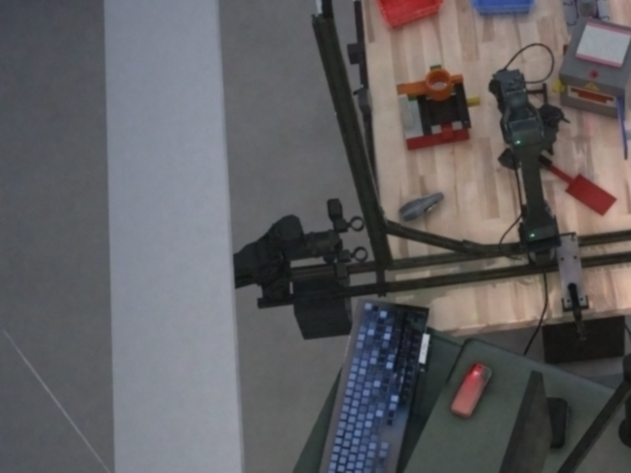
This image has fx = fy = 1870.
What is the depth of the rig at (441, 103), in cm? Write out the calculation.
Real span: about 18.7 cm
Edge pixels: (401, 111), (479, 97)
Span in pixels = sqrt((479 - 401)^2 + (111 - 97)^2) = 79 px
Depth = focal length * real span / span in pixels = 1870 * 18.7 / 79 = 442.6 cm
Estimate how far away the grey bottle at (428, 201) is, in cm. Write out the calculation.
Real span: about 8.1 cm
Edge pixels: (414, 209), (444, 194)
Span in pixels = sqrt((444 - 414)^2 + (209 - 194)^2) = 34 px
Depth = focal length * real span / span in pixels = 1870 * 8.1 / 34 = 445.5 cm
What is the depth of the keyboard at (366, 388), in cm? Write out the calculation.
Real span: about 16.5 cm
Edge pixels: (339, 382), (411, 398)
Span in pixels = sqrt((411 - 339)^2 + (398 - 382)^2) = 74 px
Depth = focal length * real span / span in pixels = 1870 * 16.5 / 74 = 417.0 cm
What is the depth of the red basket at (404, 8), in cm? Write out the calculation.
Real span: about 14.9 cm
Edge pixels: (379, 9), (439, 9)
Span in pixels = 439 - 379 = 60 px
Depth = focal length * real span / span in pixels = 1870 * 14.9 / 60 = 464.4 cm
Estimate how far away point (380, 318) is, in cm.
418.0
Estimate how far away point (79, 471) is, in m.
5.062
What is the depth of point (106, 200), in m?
5.435
